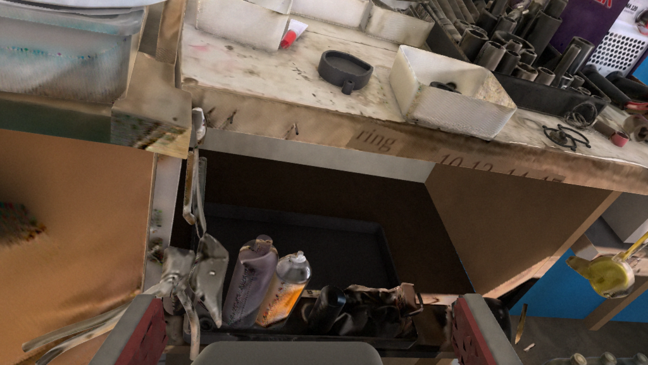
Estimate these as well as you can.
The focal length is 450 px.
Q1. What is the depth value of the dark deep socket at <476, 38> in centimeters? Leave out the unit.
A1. 54.0

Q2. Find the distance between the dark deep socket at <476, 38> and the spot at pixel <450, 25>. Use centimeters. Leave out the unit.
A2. 9.7

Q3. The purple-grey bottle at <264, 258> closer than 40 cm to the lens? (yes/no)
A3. no

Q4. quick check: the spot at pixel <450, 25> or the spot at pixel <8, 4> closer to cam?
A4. spot at pixel <8, 4>

